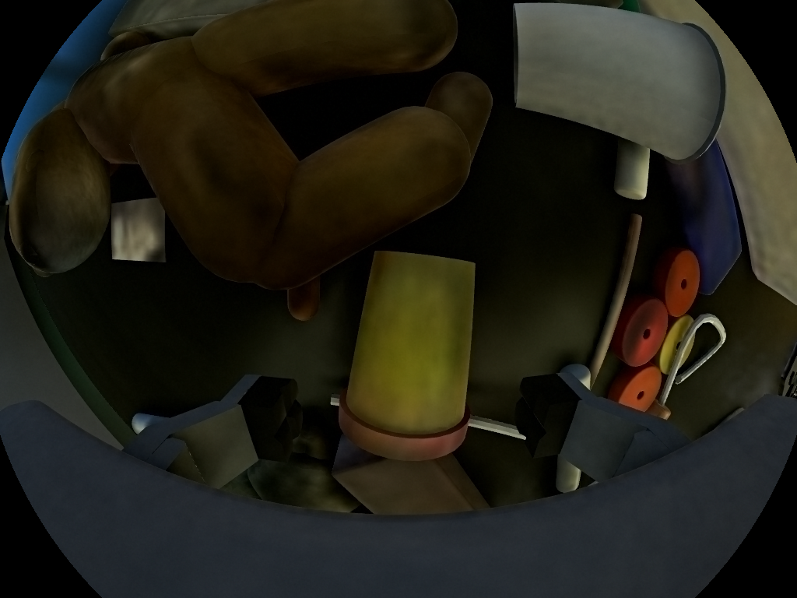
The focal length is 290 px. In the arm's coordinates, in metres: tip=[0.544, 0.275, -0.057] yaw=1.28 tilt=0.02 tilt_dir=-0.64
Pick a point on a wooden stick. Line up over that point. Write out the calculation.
Wooden stick: at (631, 234)
Going straight down, the gripper lands at: (407, 344)
Offset right in the image ≈ 0.102 m
Offset up in the image ≈ 0.049 m
Image right, in the arm's axes = (cos(yaw), sin(yaw)) = (cos(1.28), sin(1.28)) = (0.287, 0.958)
Image up, in the arm's axes = (-sin(yaw), cos(yaw)) = (-0.958, 0.287)
Move = offset right × image right + offset up × image up = 0.102 × (0.287, 0.958) + 0.049 × (-0.958, 0.287) = (-0.018, 0.112) m
Target = tip + move = (0.544, 0.275) + (-0.018, 0.112) = (0.526, 0.387) m
Length of the move = √((-0.018)² + 0.112²) = 0.113 m
Lined up to begin with (within 0.02 m)? 0.113 ≥ 0.02, so no
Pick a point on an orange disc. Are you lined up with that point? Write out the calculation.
Orange disc: at (675, 286)
Going straight down, the gripper lands at: (407, 344)
Offset right in the image ≈ 0.135 m
Offset up in the image ≈ 0.028 m
Image right, in the arm's axes = (cos(yaw), sin(yaw)) = (cos(1.28), sin(1.28)) = (0.287, 0.958)
Image up, in the arm's axes = (-sin(yaw), cos(yaw)) = (-0.958, 0.287)
Move = offset right × image right + offset up × image up = 0.135 × (0.287, 0.958) + 0.028 × (-0.958, 0.287) = (0.012, 0.137) m
Target = tip + move = (0.544, 0.275) + (0.012, 0.137) = (0.556, 0.412) m
Length of the move = √(0.012² + 0.137²) = 0.138 m
Lined up (within 0.02 m)? 0.138 ≥ 0.02, so no
